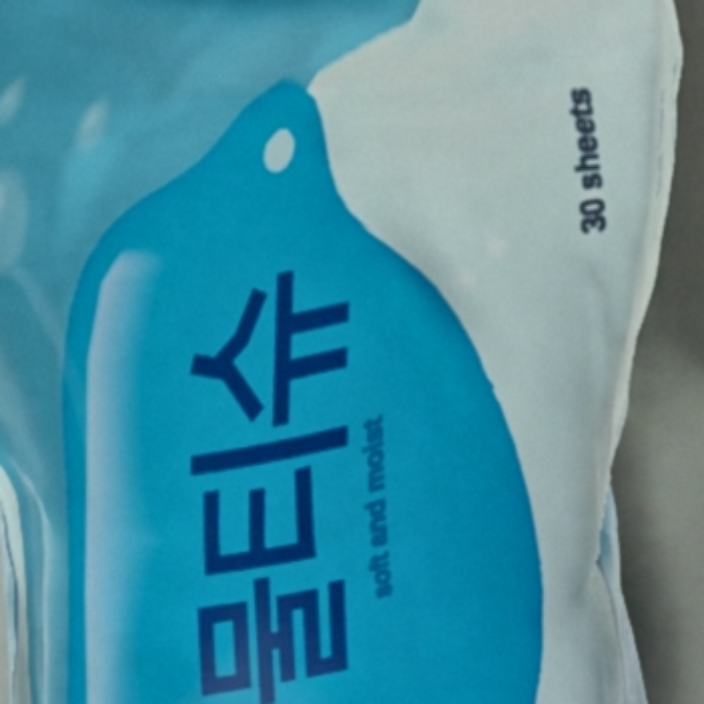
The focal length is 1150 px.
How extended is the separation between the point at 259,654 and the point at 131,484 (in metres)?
0.019

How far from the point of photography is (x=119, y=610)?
105mm

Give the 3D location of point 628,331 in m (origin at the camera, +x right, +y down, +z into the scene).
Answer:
(0.027, -0.002, 0.112)

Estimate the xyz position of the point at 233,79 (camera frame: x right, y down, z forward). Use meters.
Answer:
(-0.012, -0.027, 0.113)

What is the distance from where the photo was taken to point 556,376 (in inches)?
4.22

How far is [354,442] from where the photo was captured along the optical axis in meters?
0.104

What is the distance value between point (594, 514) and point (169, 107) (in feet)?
0.185

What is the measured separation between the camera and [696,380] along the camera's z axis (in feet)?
0.539

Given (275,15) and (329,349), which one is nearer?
(329,349)

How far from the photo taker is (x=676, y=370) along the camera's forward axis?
164 mm

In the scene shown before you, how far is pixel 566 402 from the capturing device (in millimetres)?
107

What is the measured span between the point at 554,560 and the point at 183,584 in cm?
3.4

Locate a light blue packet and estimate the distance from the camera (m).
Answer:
[245,370], 0.105 m

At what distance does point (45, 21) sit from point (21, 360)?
0.126ft

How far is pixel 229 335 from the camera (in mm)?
105

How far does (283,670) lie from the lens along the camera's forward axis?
104 mm

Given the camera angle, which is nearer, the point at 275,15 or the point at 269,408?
the point at 269,408
